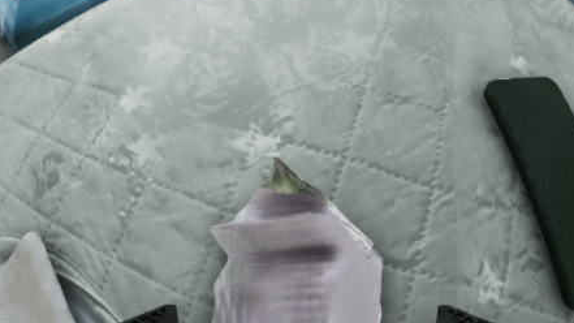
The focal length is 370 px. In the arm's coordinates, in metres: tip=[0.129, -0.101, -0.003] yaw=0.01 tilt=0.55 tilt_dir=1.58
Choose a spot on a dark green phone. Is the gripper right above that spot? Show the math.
Dark green phone: at (523, 108)
Spot straight below the gripper: (307, 317)
Gap right in the image ≈ 0.141 m
Gap up in the image ≈ 0.122 m
Image right, in the arm's axes = (cos(yaw), sin(yaw)) = (cos(0.01), sin(0.01)) = (1.000, 0.010)
Image up, in the arm's axes = (-sin(yaw), cos(yaw)) = (-0.010, 1.000)
Move = gap right × image right + gap up × image up = 0.141 × (1.000, 0.010) + 0.122 × (-0.010, 1.000) = (0.140, 0.123) m
Target = tip + move = (0.129, -0.101) + (0.140, 0.123) = (0.269, 0.022) m
Length of the move = √(0.140² + 0.123²) = 0.186 m
Lined up (within 0.02 m)? 0.186 ≥ 0.02, so no
